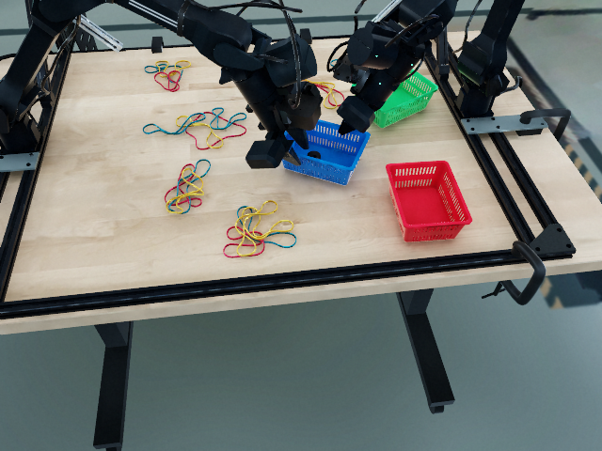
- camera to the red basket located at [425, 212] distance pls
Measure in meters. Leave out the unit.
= 0.932
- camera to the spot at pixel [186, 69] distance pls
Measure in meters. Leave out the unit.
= 1.225
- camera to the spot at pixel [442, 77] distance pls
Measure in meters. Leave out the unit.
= 1.168
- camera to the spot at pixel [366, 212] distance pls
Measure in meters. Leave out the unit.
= 0.934
